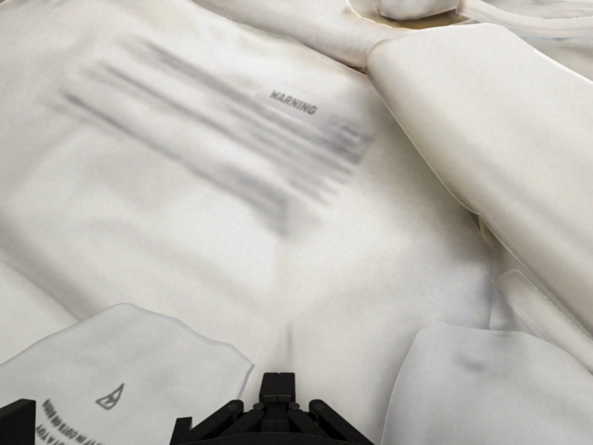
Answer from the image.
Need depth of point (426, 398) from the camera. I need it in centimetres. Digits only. 13.7
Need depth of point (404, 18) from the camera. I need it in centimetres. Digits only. 37.0
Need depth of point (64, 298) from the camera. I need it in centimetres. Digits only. 17.9
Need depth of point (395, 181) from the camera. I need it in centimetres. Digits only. 23.9
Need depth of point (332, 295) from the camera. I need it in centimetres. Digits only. 19.1
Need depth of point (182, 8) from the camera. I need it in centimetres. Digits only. 30.7
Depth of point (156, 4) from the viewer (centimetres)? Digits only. 30.5
